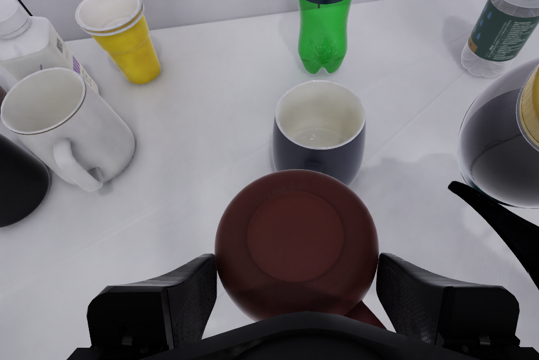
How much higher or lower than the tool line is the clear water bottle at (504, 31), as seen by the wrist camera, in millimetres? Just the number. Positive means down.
-167
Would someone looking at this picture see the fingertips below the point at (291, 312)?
no
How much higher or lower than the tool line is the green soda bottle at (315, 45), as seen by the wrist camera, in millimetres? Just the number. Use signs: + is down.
-160
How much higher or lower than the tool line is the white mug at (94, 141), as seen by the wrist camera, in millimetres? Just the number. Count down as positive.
-58
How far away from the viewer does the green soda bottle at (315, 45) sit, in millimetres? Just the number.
376
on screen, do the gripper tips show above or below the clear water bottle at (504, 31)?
below
